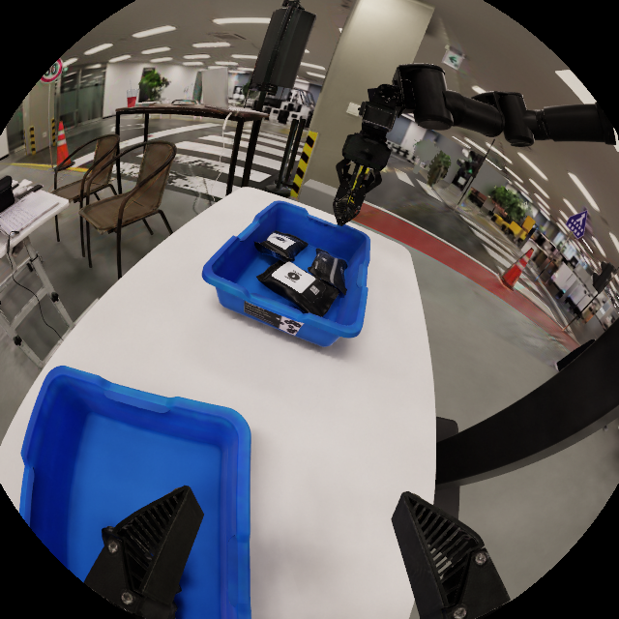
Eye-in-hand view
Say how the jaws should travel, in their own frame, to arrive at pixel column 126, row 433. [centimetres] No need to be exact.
21 cm to the left, 8 cm down and 9 cm forward

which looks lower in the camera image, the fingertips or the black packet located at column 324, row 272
the fingertips

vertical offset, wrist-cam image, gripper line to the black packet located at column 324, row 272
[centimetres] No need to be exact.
9 cm up

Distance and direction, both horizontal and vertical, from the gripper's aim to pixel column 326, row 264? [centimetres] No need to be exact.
4 cm to the right and 10 cm up

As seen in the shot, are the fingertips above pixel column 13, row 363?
no

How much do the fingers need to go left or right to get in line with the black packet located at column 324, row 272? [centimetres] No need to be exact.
3 cm to the right

